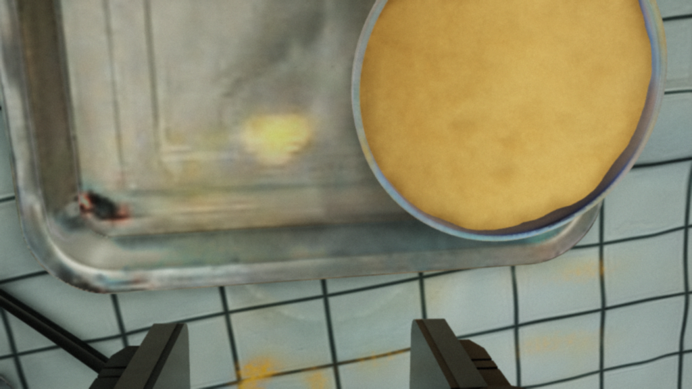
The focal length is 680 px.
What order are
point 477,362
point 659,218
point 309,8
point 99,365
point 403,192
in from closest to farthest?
point 477,362 < point 403,192 < point 309,8 < point 99,365 < point 659,218

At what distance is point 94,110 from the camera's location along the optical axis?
0.910 ft

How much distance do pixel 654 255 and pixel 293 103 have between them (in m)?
0.20

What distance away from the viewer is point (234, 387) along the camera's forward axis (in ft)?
1.09

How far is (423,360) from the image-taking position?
0.14m

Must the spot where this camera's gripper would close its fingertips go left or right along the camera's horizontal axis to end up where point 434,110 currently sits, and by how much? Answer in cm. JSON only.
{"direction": "right", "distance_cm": 4.3}

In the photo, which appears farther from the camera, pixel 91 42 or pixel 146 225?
pixel 146 225

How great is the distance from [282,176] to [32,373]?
0.14 meters

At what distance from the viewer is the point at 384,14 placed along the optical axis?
0.23 m

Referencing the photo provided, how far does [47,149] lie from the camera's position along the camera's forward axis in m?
0.27

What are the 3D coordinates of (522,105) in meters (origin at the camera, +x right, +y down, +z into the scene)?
(0.068, -0.034, 0.262)

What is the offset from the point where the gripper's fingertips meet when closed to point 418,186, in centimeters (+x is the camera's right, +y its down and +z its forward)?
(3.7, -4.1, 10.9)

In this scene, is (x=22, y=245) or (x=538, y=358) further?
(x=538, y=358)

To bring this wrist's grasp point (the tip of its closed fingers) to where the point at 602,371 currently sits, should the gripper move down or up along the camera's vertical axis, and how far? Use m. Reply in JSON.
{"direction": "down", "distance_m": 0.057}

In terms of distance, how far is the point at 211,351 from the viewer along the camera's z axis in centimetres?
32.4

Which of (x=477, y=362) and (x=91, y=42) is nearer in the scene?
(x=477, y=362)

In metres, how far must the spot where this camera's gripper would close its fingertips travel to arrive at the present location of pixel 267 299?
0.17

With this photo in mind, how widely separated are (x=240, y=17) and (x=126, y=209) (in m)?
0.10

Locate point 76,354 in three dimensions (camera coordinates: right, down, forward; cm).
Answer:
(-12.1, 7.2, 30.6)

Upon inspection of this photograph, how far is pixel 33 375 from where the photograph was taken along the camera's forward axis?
30.9 cm

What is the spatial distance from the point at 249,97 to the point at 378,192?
72 millimetres

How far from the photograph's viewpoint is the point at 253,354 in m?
0.33

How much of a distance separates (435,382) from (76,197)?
8.11 inches

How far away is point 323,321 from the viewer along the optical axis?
32.9 centimetres

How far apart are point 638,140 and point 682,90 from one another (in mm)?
87

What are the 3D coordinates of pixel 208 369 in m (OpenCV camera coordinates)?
(-0.066, 0.084, 0.327)

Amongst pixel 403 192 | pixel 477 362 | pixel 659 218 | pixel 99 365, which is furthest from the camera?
pixel 659 218
